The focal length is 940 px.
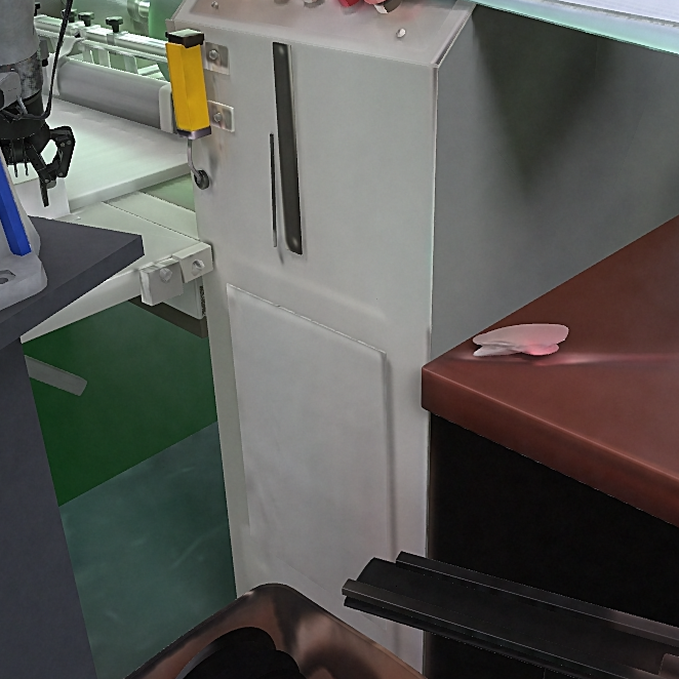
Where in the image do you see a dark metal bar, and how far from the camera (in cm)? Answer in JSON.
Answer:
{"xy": [427, 586], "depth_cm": 79.2}

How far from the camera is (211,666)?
1243 millimetres

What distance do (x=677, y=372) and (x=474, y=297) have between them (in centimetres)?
22.1

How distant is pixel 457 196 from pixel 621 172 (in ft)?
1.10

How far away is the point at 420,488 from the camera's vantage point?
108.6 cm

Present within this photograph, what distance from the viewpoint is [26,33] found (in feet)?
3.30

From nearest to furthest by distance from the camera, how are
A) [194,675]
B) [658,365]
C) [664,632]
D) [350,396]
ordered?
[664,632] → [658,365] → [350,396] → [194,675]

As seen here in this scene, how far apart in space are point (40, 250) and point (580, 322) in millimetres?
696

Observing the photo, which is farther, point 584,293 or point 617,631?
point 584,293

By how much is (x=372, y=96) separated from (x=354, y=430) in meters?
0.40

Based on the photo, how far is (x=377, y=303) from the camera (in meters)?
1.02

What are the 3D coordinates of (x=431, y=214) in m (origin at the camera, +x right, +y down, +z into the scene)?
(0.089, -0.121, 0.920)

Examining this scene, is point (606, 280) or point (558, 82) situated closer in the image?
point (558, 82)

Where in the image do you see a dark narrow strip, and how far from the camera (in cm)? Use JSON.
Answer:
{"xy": [290, 210], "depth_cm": 106.1}

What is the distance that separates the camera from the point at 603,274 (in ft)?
3.81

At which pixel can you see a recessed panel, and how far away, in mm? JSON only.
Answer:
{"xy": [285, 429], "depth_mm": 1234}

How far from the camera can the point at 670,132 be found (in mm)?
1239

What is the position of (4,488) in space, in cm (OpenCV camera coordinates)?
(-18.5, 8.2, 51.7)

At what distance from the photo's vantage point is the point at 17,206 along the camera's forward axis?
469 millimetres

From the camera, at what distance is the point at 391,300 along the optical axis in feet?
3.29
